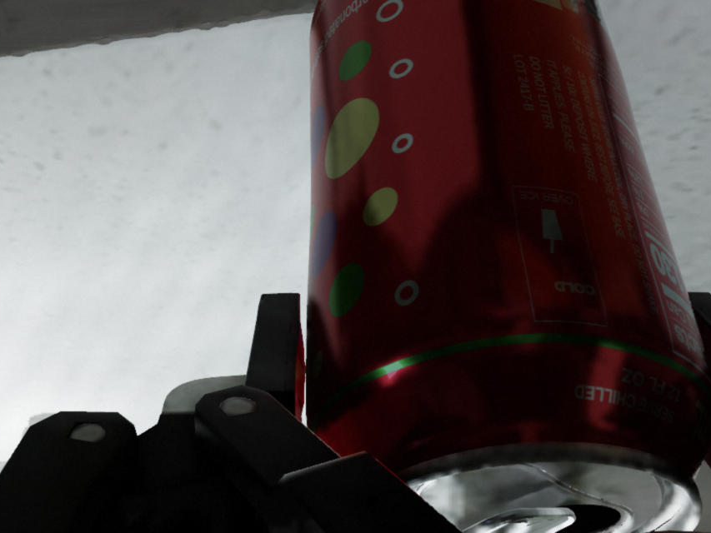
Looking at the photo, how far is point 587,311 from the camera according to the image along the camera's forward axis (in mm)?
124

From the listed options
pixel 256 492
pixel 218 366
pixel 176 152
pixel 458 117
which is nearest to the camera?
pixel 256 492

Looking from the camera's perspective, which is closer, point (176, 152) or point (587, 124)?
point (587, 124)

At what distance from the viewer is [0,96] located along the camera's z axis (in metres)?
0.271

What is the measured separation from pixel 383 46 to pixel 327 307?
0.169 feet

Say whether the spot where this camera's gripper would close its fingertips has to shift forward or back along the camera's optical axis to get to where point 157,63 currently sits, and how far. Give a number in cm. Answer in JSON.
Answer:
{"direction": "forward", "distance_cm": 9.0}

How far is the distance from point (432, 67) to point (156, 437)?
3.05 inches

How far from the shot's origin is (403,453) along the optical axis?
0.126 meters

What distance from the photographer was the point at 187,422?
0.409 feet

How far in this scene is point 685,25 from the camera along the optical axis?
26.0 centimetres

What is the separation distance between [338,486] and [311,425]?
0.156ft

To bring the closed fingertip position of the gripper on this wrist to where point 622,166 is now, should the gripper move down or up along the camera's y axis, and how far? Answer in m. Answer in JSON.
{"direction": "up", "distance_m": 0.028}

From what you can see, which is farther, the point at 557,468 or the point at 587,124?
the point at 587,124

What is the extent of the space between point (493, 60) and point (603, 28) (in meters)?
0.035

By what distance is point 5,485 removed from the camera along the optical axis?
0.101 meters

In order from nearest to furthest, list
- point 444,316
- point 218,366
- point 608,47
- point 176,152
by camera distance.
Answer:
point 444,316, point 608,47, point 176,152, point 218,366

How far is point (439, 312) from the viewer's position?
126 mm

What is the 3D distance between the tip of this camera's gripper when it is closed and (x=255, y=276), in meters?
0.188

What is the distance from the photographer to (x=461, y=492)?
0.133m

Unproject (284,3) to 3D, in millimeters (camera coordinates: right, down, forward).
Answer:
(-20, -74, 254)

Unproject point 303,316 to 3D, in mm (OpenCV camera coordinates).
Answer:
(-21, 21, 375)

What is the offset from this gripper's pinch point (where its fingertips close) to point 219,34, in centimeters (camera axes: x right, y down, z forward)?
(-6.2, -7.7, 8.2)

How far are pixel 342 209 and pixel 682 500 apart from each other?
0.069m

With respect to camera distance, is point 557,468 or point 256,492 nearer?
point 256,492

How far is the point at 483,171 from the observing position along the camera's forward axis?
0.138 m

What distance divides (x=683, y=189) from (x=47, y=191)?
0.718ft

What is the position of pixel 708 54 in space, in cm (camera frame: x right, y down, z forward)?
(10.3, -6.2, 26.9)
